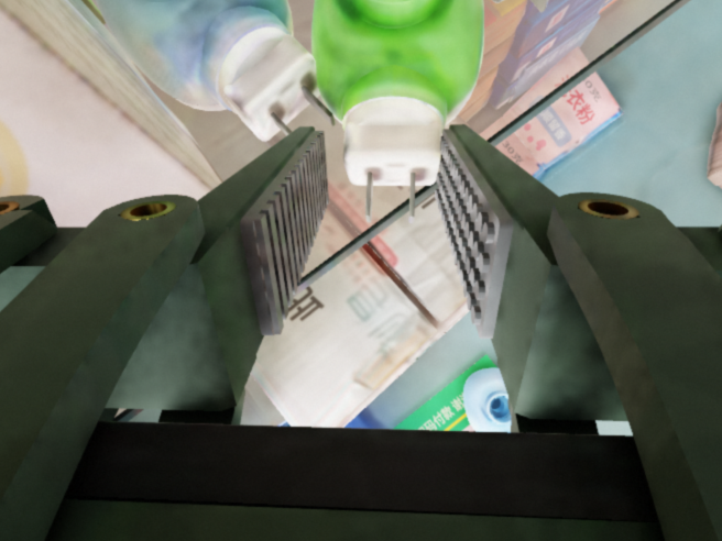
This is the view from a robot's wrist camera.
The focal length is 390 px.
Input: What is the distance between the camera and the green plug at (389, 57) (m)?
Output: About 0.104 m.
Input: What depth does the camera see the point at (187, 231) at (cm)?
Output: About 4.4 cm.
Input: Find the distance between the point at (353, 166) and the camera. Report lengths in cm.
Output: About 11.1 cm.
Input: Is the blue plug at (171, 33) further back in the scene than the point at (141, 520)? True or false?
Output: True.
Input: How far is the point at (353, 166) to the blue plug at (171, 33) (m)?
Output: About 0.063 m.
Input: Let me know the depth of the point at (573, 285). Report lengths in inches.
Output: About 1.4 in.
